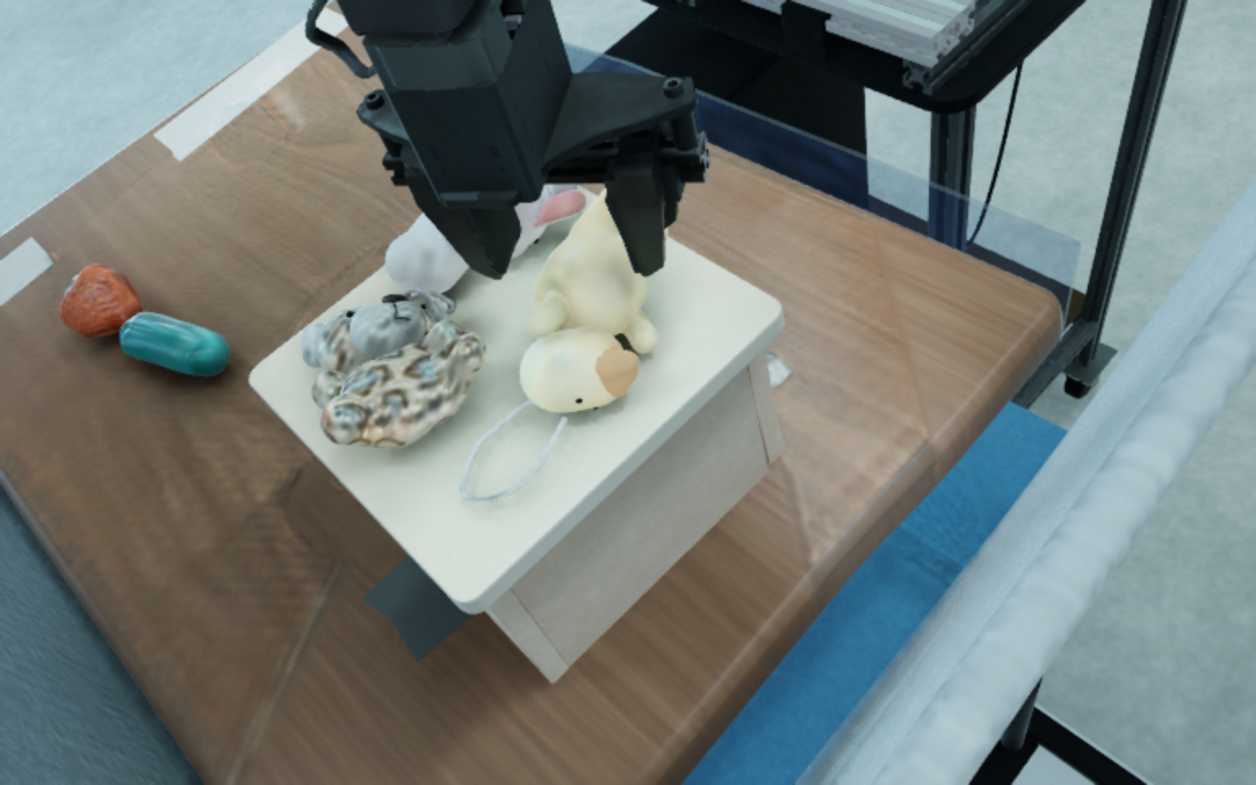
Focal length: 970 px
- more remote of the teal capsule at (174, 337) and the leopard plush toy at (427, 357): the teal capsule
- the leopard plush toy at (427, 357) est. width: 6 cm
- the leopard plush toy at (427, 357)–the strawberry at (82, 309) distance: 32 cm
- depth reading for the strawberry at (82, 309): 54 cm
